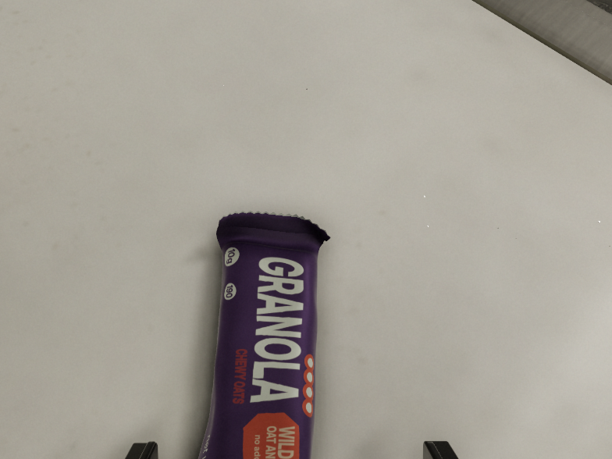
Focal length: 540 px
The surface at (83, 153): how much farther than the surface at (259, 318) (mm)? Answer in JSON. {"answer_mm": 50}
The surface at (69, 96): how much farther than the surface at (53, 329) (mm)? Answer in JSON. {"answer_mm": 53}
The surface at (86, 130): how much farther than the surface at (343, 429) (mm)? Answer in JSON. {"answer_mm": 55}
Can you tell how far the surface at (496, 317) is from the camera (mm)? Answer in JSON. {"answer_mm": 227}
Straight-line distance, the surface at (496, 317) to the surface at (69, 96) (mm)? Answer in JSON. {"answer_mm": 225}
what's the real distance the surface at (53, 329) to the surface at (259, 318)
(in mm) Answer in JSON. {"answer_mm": 85}
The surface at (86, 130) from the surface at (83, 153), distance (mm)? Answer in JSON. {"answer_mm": 13}
